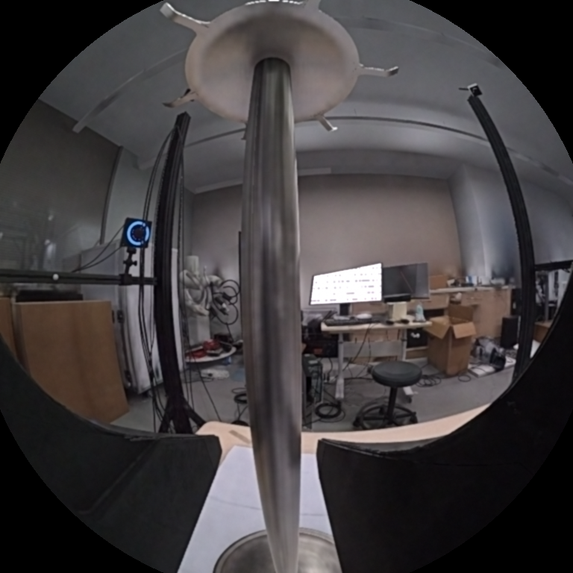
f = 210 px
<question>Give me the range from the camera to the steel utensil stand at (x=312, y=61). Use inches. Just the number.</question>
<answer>2.5</answer>
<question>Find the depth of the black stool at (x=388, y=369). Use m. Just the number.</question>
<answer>1.044</answer>
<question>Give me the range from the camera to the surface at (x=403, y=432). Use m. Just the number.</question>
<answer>0.322</answer>
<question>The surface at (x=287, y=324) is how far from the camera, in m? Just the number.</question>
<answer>0.060</answer>
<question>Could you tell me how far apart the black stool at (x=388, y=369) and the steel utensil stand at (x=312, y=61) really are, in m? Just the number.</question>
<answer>1.265</answer>
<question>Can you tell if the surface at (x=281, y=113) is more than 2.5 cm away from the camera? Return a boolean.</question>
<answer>True</answer>
